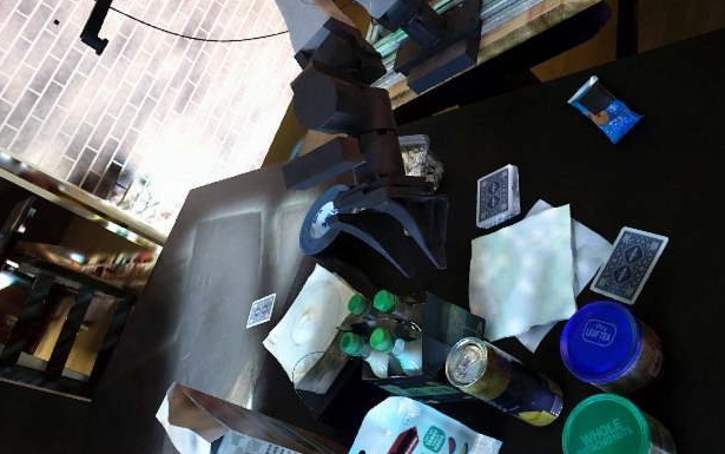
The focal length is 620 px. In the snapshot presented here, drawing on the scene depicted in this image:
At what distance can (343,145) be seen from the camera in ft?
1.936

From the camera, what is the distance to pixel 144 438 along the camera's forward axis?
146.7cm

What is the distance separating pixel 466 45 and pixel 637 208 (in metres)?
0.456

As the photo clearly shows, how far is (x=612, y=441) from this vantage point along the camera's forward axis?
1.848ft

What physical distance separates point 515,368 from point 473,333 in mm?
169

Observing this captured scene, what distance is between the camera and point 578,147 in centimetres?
86.2

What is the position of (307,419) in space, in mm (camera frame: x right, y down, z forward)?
(-93, 323, 1032)

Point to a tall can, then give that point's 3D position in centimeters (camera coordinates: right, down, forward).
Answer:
(531, 388), at (18.1, 17.3, 65.1)

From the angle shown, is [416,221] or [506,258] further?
[506,258]

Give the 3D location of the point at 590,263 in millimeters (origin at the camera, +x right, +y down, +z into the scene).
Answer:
(281, 45, 752)

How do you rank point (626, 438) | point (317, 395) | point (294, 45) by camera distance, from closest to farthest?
point (626, 438), point (294, 45), point (317, 395)

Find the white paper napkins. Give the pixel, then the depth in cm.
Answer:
(514, 263), 83.6 cm

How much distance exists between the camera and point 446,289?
3.042 feet

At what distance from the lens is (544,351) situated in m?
0.743

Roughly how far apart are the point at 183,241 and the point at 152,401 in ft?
1.796

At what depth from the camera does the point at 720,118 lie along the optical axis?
71.4 centimetres

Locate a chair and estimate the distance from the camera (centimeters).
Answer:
(107, 290), 212.4 centimeters

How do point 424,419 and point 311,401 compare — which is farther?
point 311,401

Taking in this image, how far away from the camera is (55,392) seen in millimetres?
1915

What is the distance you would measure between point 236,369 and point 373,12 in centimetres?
75.8
